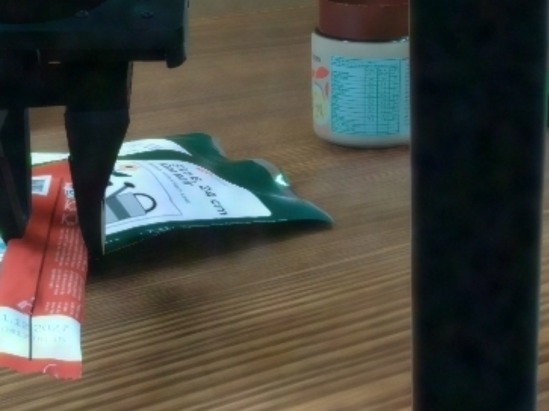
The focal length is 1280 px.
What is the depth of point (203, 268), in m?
0.573
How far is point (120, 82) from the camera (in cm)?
40.4
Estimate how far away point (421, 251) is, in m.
0.235
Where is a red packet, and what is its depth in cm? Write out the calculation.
Position in the image: (18, 328)
Opposite edges: (0, 265), (87, 270)
Span in pixels = sqrt((87 - 0)^2 + (270 - 265)^2) = 87 px
Real span ≈ 3.0 cm
Depth = focal length * real span / span in pixels = 1280 * 3.0 / 87 = 44.1 cm
